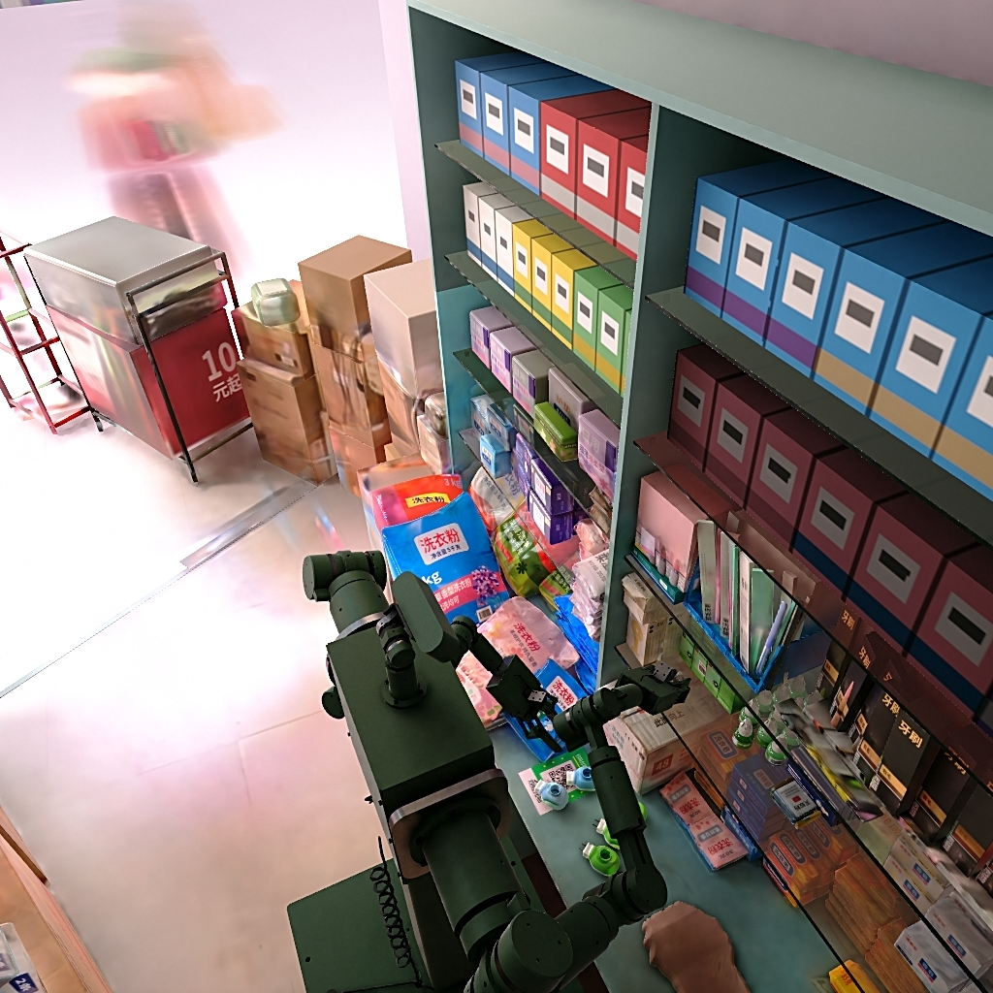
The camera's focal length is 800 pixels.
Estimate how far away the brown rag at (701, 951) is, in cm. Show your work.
Physical size ≈ 15.7 cm
Endpoints: (657, 968), (730, 940)
Apparent size = sqrt((730 - 657)^2 + (968 - 940)^2) = 78 px
Distance from the camera = focal length * physical size / apparent size = 800 * 15.7 / 78 = 161.0 cm
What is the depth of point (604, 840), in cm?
178.8
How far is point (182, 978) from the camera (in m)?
2.15
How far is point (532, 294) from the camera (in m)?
1.86
